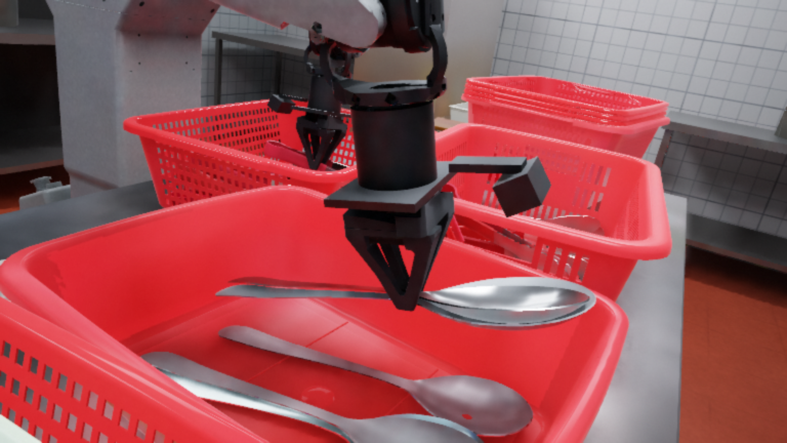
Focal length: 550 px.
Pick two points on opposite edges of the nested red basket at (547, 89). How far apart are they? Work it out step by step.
True span: about 35.1 cm
Edge pixels: (486, 76), (652, 110)
Apparent span = sqrt((652 - 486)^2 + (110 - 76)^2) = 169 px
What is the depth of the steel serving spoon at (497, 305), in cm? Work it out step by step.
True span: about 10.0 cm
Edge pixels: (434, 305), (583, 305)
Apparent span = 583 - 434 = 149 px
Depth = focal length * true span / apparent span = 550 * 10.0 / 149 = 36.9 cm
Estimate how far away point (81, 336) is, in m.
0.323
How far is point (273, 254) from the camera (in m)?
0.620
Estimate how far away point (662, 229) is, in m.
0.534
